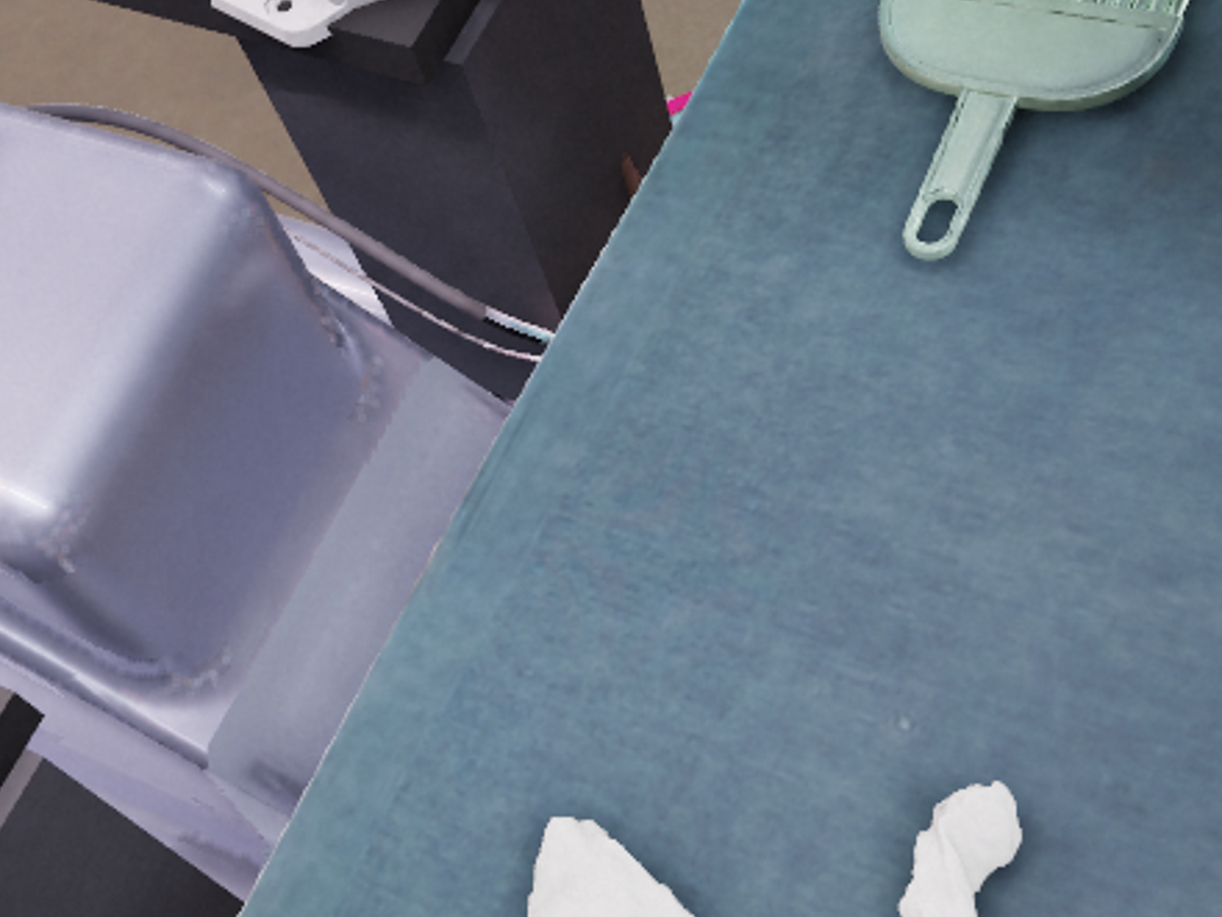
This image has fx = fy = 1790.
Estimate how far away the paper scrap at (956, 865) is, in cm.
58.1
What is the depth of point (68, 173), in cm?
80.6
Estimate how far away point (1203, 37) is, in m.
0.707
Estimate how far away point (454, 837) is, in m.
0.654
